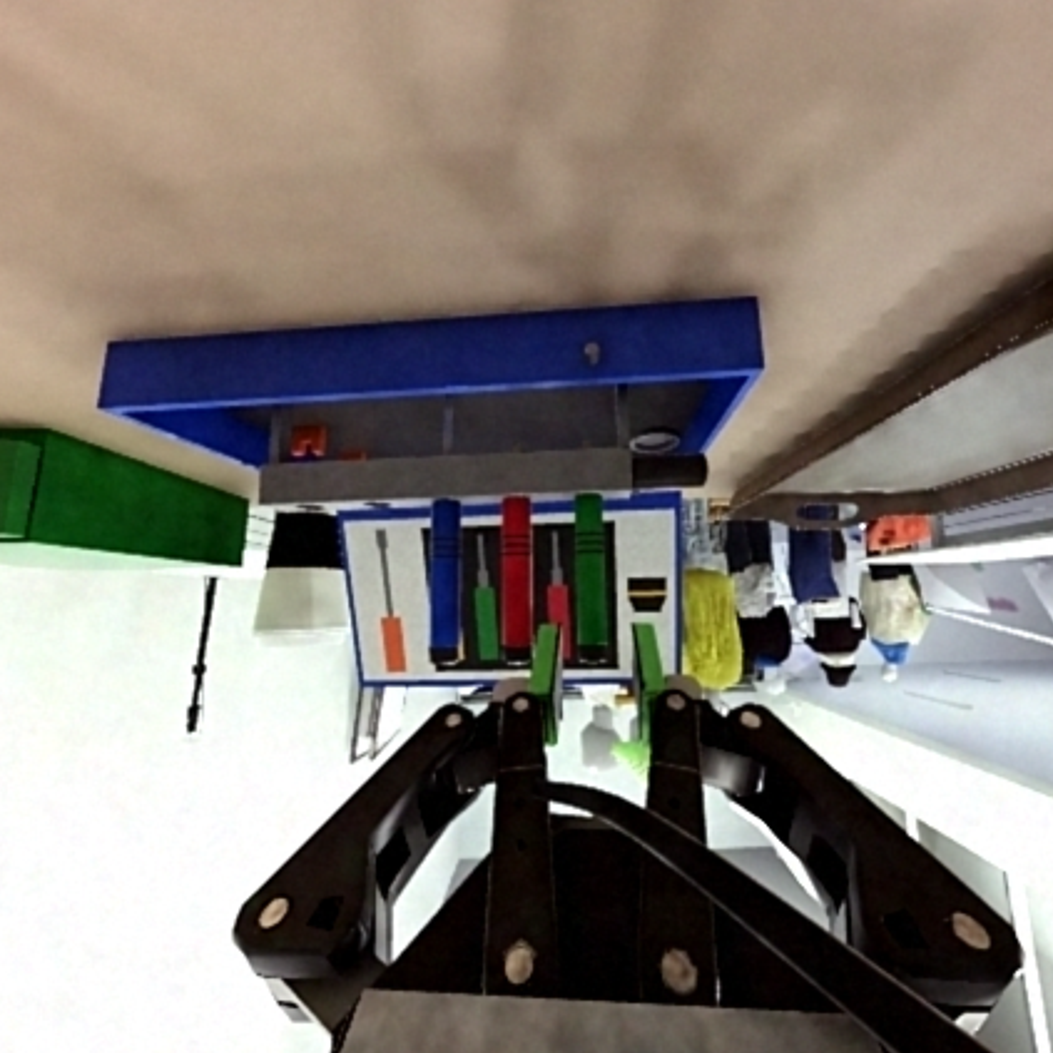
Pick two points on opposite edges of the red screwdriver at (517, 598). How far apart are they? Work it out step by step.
Actual size ≈ 7.5 cm
Endpoints: (517, 495), (517, 664)
Apparent size = 664 − 495 = 169 px
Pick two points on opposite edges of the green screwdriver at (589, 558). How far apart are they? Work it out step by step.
Actual size ≈ 7.4 cm
Endpoints: (587, 493), (593, 661)
Apparent size = √((593 − 587)² + (661 − 493)²) = 168 px
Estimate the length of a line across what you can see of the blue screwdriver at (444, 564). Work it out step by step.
Actual size ≈ 7.4 cm
Endpoints: (444, 500), (444, 664)
Apparent size = 664 − 500 = 164 px
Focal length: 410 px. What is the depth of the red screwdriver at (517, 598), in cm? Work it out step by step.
Depth = focal length × actual size ÷ apparent size = 410 × 7.5 ÷ 169 = 18.2 cm
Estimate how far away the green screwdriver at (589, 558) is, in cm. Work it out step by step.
Depth = focal length × actual size ÷ apparent size = 410 × 7.4 ÷ 168 = 18.1 cm
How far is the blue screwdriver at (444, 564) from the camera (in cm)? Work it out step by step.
Depth = focal length × actual size ÷ apparent size = 410 × 7.4 ÷ 164 = 18.5 cm
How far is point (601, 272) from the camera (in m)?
0.167
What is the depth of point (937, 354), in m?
0.224
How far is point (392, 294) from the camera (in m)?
0.177
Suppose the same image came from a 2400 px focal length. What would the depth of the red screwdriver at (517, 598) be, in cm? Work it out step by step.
Depth = focal length × actual size ÷ apparent size = 2400 × 7.5 ÷ 169 = 106.5 cm
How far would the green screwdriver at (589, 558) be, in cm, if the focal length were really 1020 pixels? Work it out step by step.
Depth = focal length × actual size ÷ apparent size = 1020 × 7.4 ÷ 168 = 44.9 cm
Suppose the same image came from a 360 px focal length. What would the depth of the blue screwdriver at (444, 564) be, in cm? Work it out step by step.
Depth = focal length × actual size ÷ apparent size = 360 × 7.4 ÷ 164 = 16.2 cm
